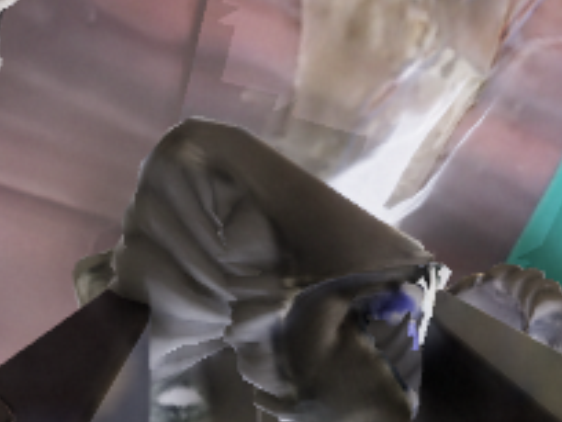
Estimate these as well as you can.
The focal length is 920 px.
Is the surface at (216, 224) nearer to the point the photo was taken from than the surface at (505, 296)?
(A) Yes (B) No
(A)
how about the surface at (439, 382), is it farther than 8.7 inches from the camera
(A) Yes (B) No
(B)
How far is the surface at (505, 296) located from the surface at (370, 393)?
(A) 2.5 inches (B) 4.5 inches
(B)
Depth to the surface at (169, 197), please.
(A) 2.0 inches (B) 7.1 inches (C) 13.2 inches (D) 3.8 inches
(D)
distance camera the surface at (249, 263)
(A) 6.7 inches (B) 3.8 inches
(B)
